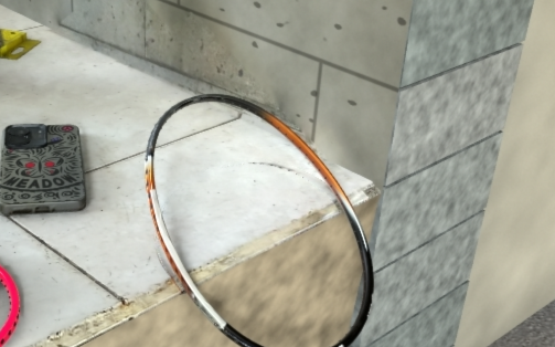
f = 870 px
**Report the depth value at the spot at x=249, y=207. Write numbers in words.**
seventy-eight centimetres

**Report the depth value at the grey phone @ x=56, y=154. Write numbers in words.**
eighty-two centimetres

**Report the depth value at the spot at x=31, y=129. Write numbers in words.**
eighty-six centimetres

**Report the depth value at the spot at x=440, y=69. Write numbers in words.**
eighty-three centimetres

